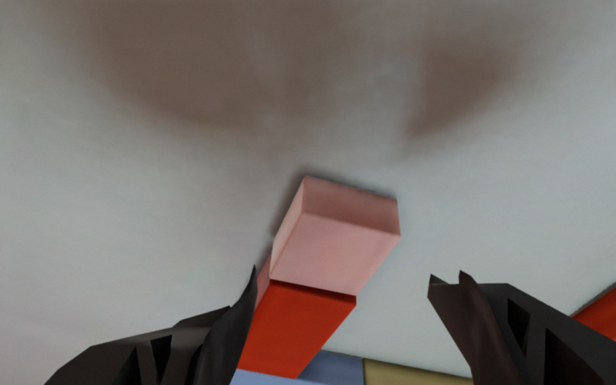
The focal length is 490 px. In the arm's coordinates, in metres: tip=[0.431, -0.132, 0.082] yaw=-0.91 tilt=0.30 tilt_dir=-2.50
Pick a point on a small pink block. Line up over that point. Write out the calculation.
Small pink block: pixel (358, 222)
Where the gripper would land: (331, 143)
Offset right in the image ≈ 0.007 m
Offset up in the image ≈ -0.016 m
Image right, in the arm's axes = (cos(yaw), sin(yaw)) = (cos(-0.91), sin(-0.91)) = (0.614, -0.790)
Image up, in the arm's axes = (-sin(yaw), cos(yaw)) = (0.790, 0.614)
Move = offset right * image right + offset up * image up = 0.007 * (0.614, -0.790) + (-0.016) * (0.790, 0.614) = (-0.008, -0.015) m
New position = tip + move = (0.431, -0.132) + (-0.008, -0.015) = (0.423, -0.147) m
Distance to move = sqrt((-0.008)^2 + (-0.015)^2) = 0.017 m
Already lined up (within 0.02 m)? 0.017 < 0.02, so yes
